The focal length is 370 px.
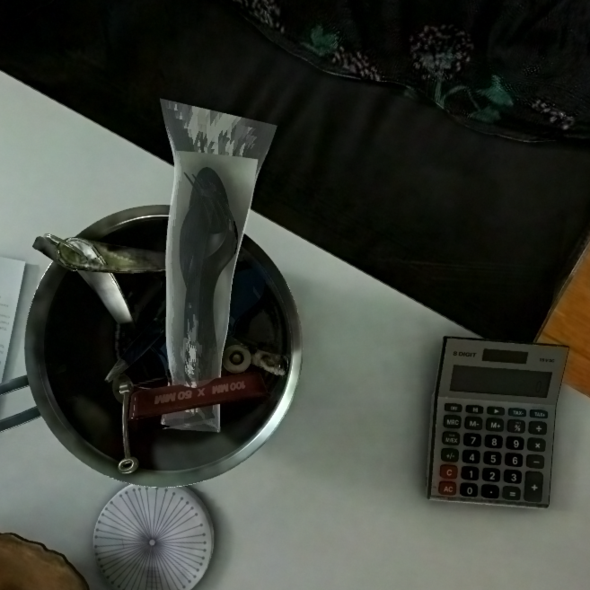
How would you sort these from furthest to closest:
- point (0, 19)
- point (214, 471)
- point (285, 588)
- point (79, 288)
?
1. point (0, 19)
2. point (285, 588)
3. point (79, 288)
4. point (214, 471)

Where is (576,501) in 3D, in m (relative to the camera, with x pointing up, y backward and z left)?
(-0.182, -0.320, -0.248)

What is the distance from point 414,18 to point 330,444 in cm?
55.5

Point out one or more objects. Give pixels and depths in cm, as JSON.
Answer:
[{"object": "calculator", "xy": [501, 419], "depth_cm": 30.7}, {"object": "metal utensil", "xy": [74, 257], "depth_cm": 21.7}, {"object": "white round disc", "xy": [156, 548], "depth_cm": 30.6}, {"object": "plastic packaging", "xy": [198, 240], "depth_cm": 21.3}]

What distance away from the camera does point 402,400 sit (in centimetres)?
32.6

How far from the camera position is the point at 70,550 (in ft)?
1.03

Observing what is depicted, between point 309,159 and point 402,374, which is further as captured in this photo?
point 309,159

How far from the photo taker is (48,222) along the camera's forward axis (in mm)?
337

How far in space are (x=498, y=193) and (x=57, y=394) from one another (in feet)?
1.98

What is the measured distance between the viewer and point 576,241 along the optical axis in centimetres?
56.0

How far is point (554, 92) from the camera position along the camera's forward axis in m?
0.50

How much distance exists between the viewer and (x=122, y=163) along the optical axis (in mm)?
342

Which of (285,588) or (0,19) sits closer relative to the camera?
(285,588)

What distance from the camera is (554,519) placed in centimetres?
31.9

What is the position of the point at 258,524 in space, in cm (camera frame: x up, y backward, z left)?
(-20.3, -31.7, 3.2)

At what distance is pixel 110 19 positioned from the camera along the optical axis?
0.58 meters

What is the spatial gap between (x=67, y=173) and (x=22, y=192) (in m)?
0.04

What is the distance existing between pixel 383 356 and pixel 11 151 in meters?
0.39
